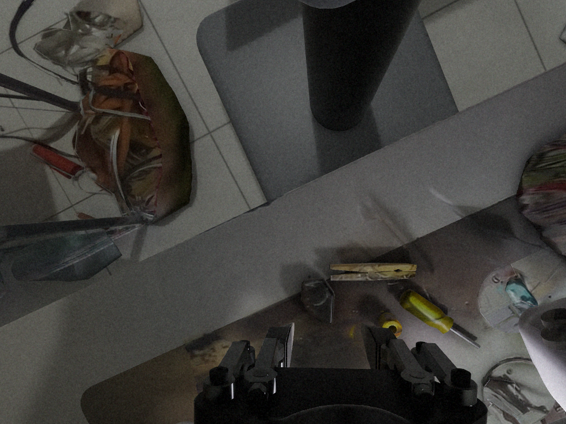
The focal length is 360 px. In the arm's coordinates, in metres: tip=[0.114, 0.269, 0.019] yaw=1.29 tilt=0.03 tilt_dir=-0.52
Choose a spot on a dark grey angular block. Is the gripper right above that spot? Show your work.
Dark grey angular block: at (320, 292)
Where the gripper would land: (325, 295)
Error right in the image ≈ -0.004 m
Error up in the image ≈ 0.003 m
Image right, in the arm's axes = (cos(yaw), sin(yaw)) = (cos(1.29), sin(1.29)) = (0.277, 0.961)
Image up, in the arm's axes = (-sin(yaw), cos(yaw)) = (-0.961, 0.277)
Move = error right × image right + error up × image up = -0.004 × (0.277, 0.961) + 0.003 × (-0.961, 0.277) = (-0.004, -0.003) m
Goal = tip + move = (0.114, 0.269) + (-0.004, -0.003) = (0.110, 0.266) m
Length of the move = √((-0.004)² + (-0.003)²) = 0.005 m
Lined up (within 0.02 m)? 0.005 < 0.02, so yes
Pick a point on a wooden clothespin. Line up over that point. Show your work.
Wooden clothespin: at (388, 270)
Where the gripper would land: (325, 295)
Error right in the image ≈ 0.055 m
Error up in the image ≈ 0.022 m
Image right, in the arm's axes = (cos(yaw), sin(yaw)) = (cos(1.29), sin(1.29)) = (0.277, 0.961)
Image up, in the arm's axes = (-sin(yaw), cos(yaw)) = (-0.961, 0.277)
Move = error right × image right + error up × image up = 0.055 × (0.277, 0.961) + 0.022 × (-0.961, 0.277) = (-0.006, 0.059) m
Goal = tip + move = (0.114, 0.269) + (-0.006, 0.059) = (0.108, 0.328) m
Length of the move = √((-0.006)² + 0.059²) = 0.059 m
Lined up before moving (within 0.02 m)? 0.059 ≥ 0.02, so no
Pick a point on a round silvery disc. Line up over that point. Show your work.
Round silvery disc: at (534, 393)
Where the gripper would land: (325, 295)
Error right in the image ≈ 0.191 m
Error up in the image ≈ -0.091 m
Image right, in the arm's axes = (cos(yaw), sin(yaw)) = (cos(1.29), sin(1.29)) = (0.277, 0.961)
Image up, in the arm's axes = (-sin(yaw), cos(yaw)) = (-0.961, 0.277)
Move = error right × image right + error up × image up = 0.191 × (0.277, 0.961) + (-0.091) × (-0.961, 0.277) = (0.140, 0.158) m
Goal = tip + move = (0.114, 0.269) + (0.140, 0.158) = (0.254, 0.427) m
Length of the move = √(0.140² + 0.158²) = 0.211 m
Lined up before moving (within 0.02 m)? 0.211 ≥ 0.02, so no
